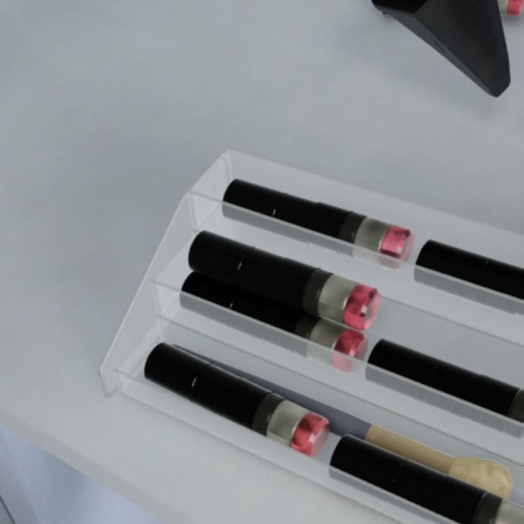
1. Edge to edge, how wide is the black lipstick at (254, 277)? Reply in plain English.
About 18 millimeters across.
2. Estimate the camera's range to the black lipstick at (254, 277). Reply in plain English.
About 384 millimeters from the camera.
